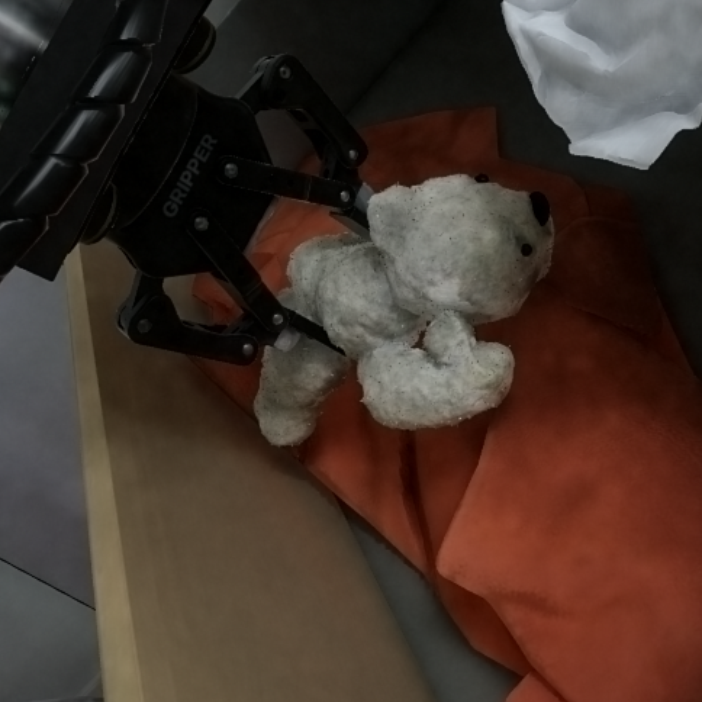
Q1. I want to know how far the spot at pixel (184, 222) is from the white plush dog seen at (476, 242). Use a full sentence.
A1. The actual distance between the spot at pixel (184, 222) and the white plush dog seen at (476, 242) is close to 0.121 m.

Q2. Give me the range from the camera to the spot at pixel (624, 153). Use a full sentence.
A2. The estimated depth of the spot at pixel (624, 153) from the camera is 0.197 m.

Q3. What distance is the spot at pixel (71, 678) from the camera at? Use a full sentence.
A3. The camera's distance to the spot at pixel (71, 678) comes out to 1.266 m.

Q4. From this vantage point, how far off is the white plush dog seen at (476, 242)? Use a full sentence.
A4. The depth of the white plush dog seen at (476, 242) is 0.336 m.

